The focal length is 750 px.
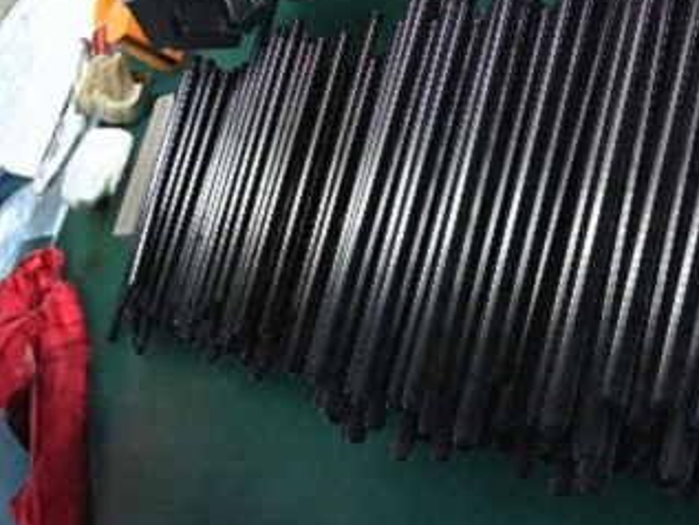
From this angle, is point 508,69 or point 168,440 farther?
point 168,440

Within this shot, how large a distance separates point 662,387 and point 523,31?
143 mm

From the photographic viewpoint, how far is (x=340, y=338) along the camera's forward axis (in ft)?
1.016

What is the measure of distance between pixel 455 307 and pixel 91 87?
0.566m

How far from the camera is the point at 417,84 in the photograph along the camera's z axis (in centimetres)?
32.8

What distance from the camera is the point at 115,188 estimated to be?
27.47 inches

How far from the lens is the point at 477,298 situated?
27.6 centimetres

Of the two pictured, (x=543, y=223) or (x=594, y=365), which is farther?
(x=543, y=223)

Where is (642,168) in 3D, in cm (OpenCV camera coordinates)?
(9.1, -2.9, 24.9)

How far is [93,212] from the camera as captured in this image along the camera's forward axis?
2.313ft

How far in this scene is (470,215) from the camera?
28.2 cm

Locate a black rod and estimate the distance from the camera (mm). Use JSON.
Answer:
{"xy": [270, 18], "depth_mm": 500}

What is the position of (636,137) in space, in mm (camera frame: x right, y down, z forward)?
(90, -39, 253)

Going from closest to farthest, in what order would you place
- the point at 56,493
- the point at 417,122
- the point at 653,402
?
the point at 653,402 < the point at 417,122 < the point at 56,493

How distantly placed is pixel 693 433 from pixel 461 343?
79 mm

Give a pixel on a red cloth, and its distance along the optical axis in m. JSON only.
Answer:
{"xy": [27, 303], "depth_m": 0.687}

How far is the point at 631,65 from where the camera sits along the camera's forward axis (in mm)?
255

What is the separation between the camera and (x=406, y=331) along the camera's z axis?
0.936 feet

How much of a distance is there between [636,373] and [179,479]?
340 millimetres
